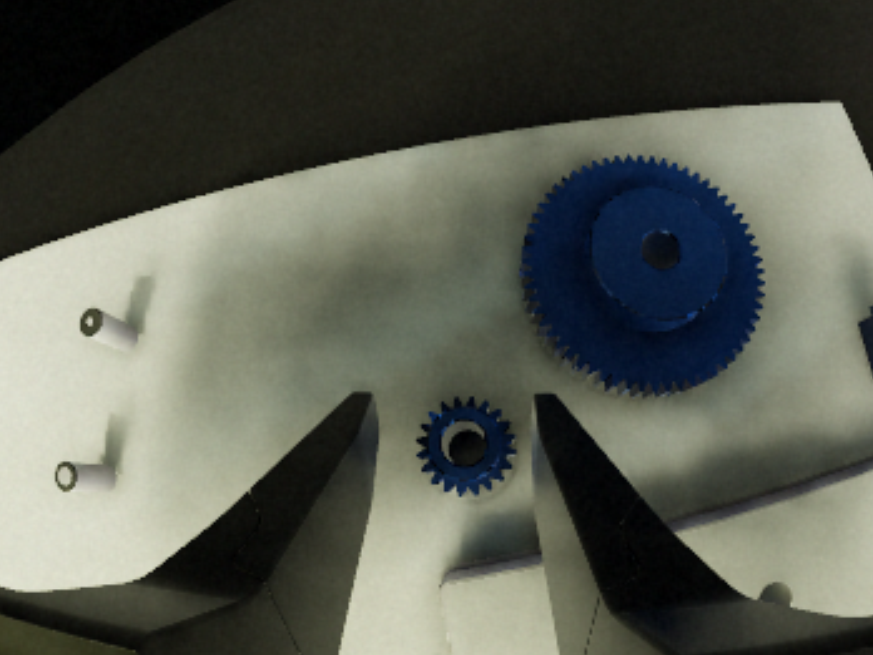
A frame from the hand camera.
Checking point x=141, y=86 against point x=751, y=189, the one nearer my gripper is point x=751, y=189.
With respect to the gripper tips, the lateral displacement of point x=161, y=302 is 0.084 m to the left.
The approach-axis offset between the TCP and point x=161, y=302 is 0.044 m.
